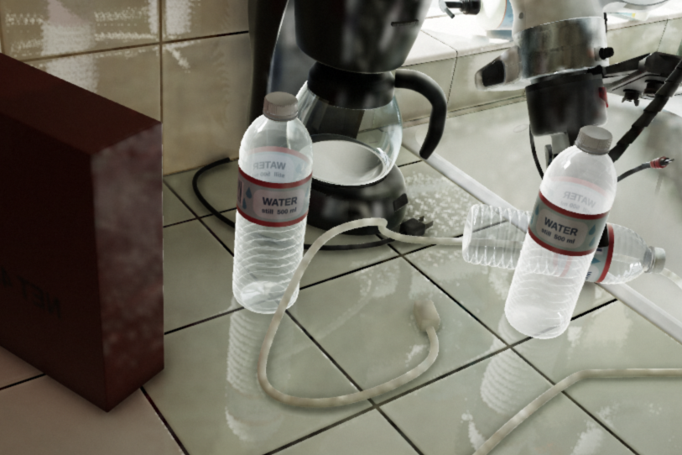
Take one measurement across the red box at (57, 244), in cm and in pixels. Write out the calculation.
Physical span: about 25.4 cm
Endpoints: (19, 61), (91, 402)
Span in the image = sqrt((91 - 19)^2 + (402 - 61)^2) = 349 px
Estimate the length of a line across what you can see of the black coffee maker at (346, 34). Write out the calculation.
Physical span: about 17.3 cm
Endpoints: (249, 33), (417, 35)
Span in the image = sqrt((417 - 249)^2 + (35 - 33)^2) = 168 px
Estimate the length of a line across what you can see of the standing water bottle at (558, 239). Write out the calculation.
Physical span: about 6.0 cm
Endpoints: (527, 229), (595, 251)
Span in the image = sqrt((595 - 527)^2 + (251 - 229)^2) = 71 px
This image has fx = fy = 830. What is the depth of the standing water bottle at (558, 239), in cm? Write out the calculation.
Distance from the camera = focal length * physical span / span in the image = 830 * 6.0 / 71 = 70.1 cm
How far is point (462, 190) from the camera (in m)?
0.969
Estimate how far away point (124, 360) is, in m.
0.618
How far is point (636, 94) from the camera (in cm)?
84.2
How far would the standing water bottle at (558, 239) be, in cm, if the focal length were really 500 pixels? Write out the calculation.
Distance from the camera = focal length * physical span / span in the image = 500 * 6.0 / 71 = 42.3 cm
